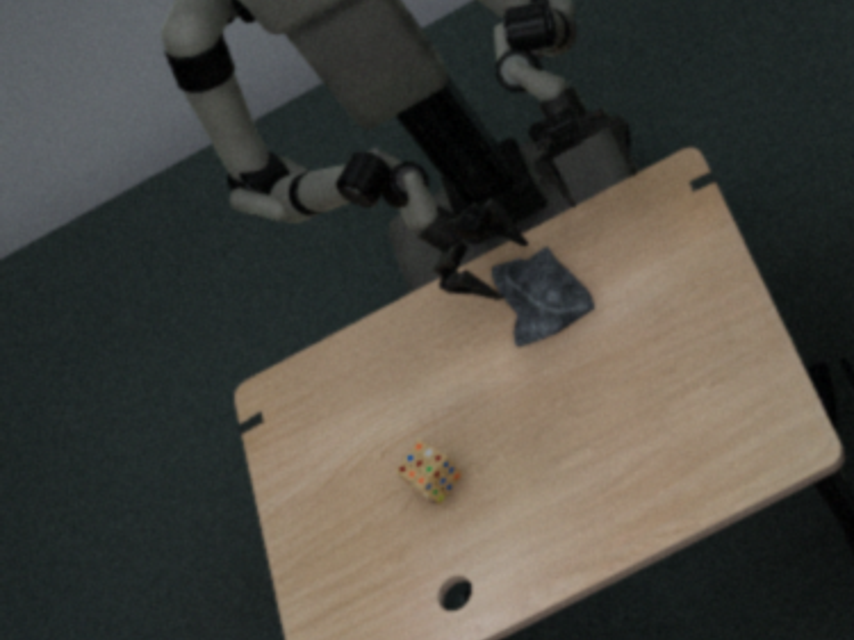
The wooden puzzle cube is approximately 8 centimetres in width.
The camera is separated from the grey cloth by 275 centimetres.
